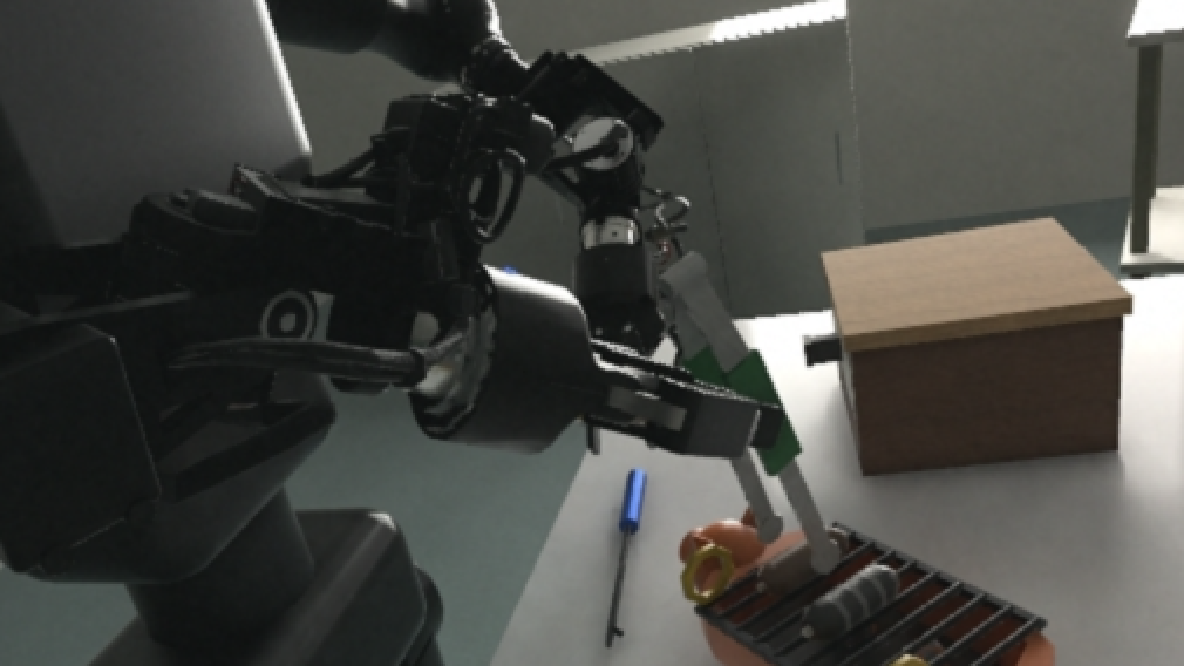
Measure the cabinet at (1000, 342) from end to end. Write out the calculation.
True size: about 24.0 cm
Edges: (806, 363), (1122, 330)
Size in the image = sqrt((1122 - 806)^2 + (363 - 330)^2) = 318 px
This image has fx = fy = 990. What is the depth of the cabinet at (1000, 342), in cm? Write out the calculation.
Depth = focal length * true size / size in the image = 990 * 24.0 / 318 = 74.7 cm
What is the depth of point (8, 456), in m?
0.252
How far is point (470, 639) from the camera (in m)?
1.956
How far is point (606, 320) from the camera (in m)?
0.843
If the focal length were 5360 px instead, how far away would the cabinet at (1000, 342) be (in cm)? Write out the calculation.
Depth = focal length * true size / size in the image = 5360 * 24.0 / 318 = 404.5 cm
